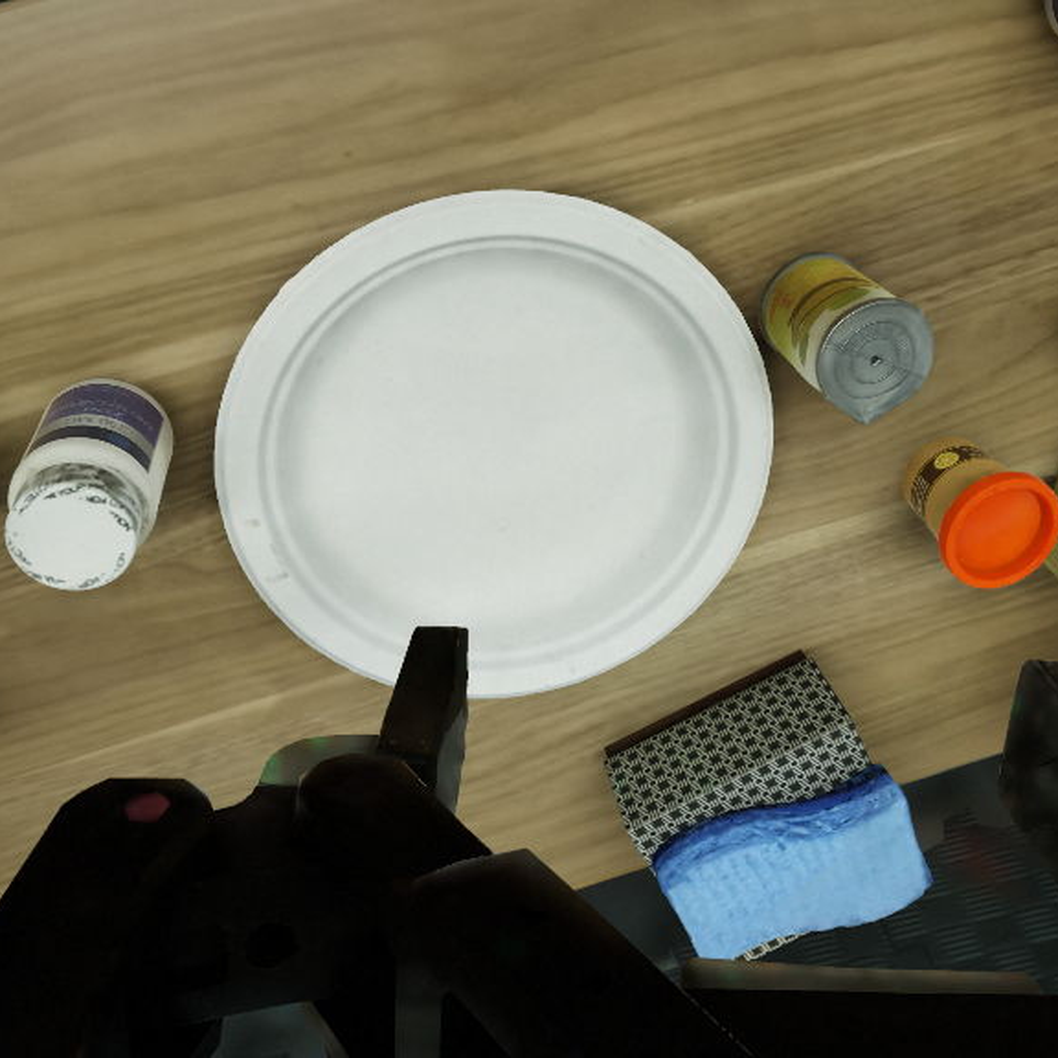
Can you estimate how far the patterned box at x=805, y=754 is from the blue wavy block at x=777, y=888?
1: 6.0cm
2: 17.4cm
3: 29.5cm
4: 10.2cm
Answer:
1
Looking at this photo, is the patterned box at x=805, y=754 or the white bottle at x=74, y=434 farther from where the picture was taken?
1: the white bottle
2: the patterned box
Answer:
2
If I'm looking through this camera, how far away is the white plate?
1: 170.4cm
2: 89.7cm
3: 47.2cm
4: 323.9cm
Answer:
3
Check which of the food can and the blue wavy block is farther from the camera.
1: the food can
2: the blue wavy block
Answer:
2
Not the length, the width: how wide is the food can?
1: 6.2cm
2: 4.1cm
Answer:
2
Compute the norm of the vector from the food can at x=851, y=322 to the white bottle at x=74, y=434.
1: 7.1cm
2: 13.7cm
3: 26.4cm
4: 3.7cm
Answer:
3
